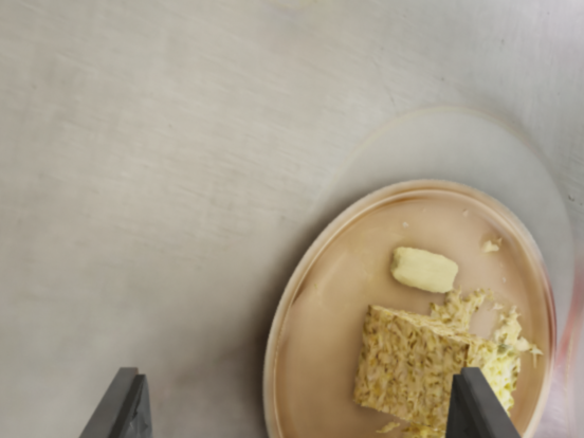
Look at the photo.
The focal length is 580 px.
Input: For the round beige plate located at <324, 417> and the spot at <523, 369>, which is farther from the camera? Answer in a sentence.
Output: Of the pair the round beige plate located at <324, 417> and the spot at <523, 369>, the one farther out is the spot at <523, 369>.
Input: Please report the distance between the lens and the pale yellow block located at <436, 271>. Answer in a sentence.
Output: Looking through the camera, the pale yellow block located at <436, 271> is about 458 mm away.
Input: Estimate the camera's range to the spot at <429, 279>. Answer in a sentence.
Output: Seen from the camera, the spot at <429, 279> lies at a depth of 455 mm.
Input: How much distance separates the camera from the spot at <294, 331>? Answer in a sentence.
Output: The spot at <294, 331> has a depth from the camera of 418 mm.
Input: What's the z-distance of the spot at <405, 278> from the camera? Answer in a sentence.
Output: The z-distance from the camera to the spot at <405, 278> is 448 mm.
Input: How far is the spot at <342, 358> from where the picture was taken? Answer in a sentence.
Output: The depth of the spot at <342, 358> is 437 mm.
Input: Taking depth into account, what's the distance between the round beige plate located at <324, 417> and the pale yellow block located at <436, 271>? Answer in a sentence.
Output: The pale yellow block located at <436, 271> lies at a distance from the round beige plate located at <324, 417> of about 142 mm.
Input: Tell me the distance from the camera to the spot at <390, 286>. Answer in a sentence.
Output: The distance from the camera to the spot at <390, 286> is 456 mm.
